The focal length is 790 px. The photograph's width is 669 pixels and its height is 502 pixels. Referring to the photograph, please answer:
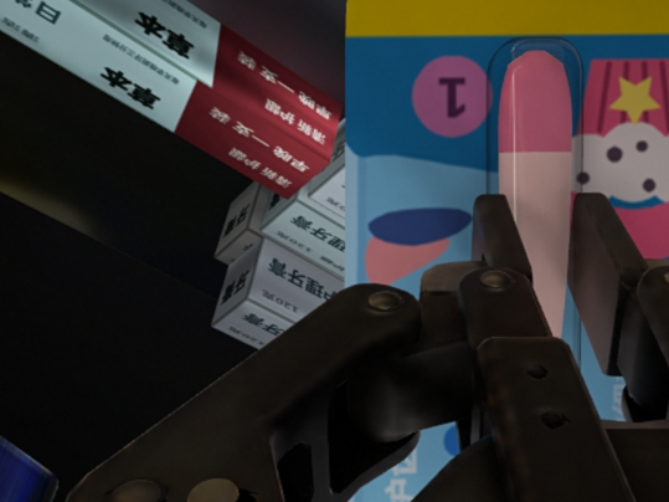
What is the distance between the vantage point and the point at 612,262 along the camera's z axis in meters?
0.13

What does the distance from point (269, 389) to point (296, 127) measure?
319 mm

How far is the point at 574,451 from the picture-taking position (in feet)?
0.27

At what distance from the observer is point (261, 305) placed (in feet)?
1.46

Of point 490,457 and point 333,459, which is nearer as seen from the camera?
point 490,457

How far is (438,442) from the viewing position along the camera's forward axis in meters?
0.18

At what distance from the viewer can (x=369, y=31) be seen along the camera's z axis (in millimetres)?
173

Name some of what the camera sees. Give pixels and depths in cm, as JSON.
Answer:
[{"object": "red white toothpaste box", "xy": [106, 34], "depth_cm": 37.1}]

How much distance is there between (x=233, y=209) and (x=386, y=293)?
0.40 metres

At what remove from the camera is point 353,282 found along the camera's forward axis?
17.9 centimetres

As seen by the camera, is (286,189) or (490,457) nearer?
(490,457)

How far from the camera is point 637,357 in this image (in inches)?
4.95

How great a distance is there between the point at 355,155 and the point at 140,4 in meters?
0.25

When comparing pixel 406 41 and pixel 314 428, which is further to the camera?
pixel 406 41

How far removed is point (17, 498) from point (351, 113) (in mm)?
188

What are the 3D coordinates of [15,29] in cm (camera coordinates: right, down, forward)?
(-14.7, -10.2, 37.7)

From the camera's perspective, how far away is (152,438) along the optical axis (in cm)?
9.4

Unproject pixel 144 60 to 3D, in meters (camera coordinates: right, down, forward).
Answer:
(-0.089, -0.090, 0.379)
